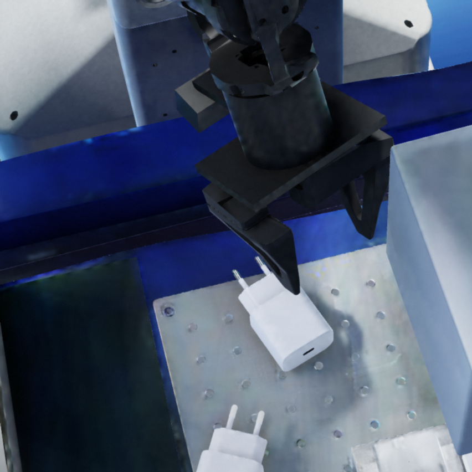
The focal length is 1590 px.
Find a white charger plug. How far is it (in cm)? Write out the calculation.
Position in the image: (286, 315)
Endpoints: (252, 328), (304, 291)
Size in pixels = √((304 - 252)² + (328 - 291)²) = 64 px
Physical size ≈ 4.2 cm
Depth = focal length · physical size / size in pixels = 1590 · 4.2 / 64 = 104.3 cm
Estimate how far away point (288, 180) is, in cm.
93.8
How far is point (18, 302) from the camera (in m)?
1.100
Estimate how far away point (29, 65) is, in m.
1.638
